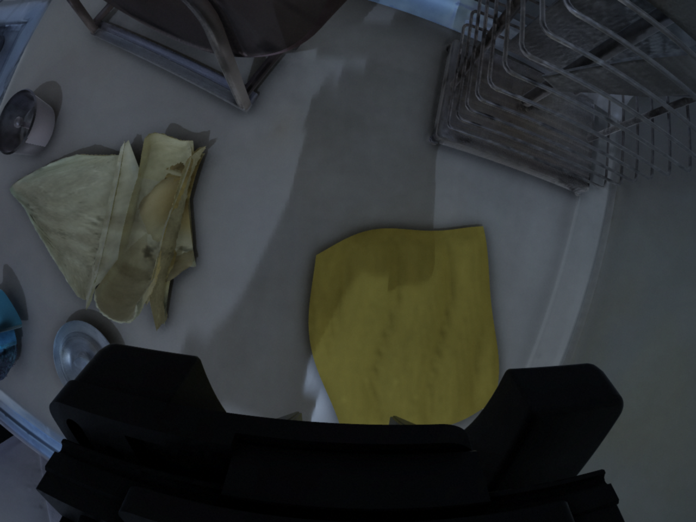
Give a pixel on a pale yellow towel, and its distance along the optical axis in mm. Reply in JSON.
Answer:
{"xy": [132, 210], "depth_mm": 243}

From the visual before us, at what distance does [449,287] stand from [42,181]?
15.33 inches

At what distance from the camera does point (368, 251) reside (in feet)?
0.844

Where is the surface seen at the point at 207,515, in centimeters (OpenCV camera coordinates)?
(-1.4, 2.5, 2.7)

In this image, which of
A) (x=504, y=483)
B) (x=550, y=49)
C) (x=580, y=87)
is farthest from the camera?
(x=550, y=49)

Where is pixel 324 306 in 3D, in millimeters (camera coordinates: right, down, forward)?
(-17, 34, 261)

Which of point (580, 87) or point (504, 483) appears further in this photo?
point (580, 87)

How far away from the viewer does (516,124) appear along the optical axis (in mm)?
255

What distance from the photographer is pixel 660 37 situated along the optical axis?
0.130 m

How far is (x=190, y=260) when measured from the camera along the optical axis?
0.257m

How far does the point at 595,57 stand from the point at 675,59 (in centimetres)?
3.9

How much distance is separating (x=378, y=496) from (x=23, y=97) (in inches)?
16.87

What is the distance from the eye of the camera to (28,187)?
252 mm

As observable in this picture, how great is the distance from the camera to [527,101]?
0.158 meters

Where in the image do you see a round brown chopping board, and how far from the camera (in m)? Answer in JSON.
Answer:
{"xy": [254, 22], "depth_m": 0.151}

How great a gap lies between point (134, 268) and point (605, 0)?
0.372 m

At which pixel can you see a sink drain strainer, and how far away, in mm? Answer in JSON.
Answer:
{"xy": [36, 128], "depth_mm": 227}

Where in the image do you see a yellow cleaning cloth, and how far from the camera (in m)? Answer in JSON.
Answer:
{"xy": [395, 357], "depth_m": 0.250}

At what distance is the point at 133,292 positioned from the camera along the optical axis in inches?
8.81

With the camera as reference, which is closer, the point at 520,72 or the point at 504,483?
the point at 504,483

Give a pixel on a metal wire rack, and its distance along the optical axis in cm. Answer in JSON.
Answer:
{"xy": [479, 112], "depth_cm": 19.2}

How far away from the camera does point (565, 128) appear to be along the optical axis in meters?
0.257
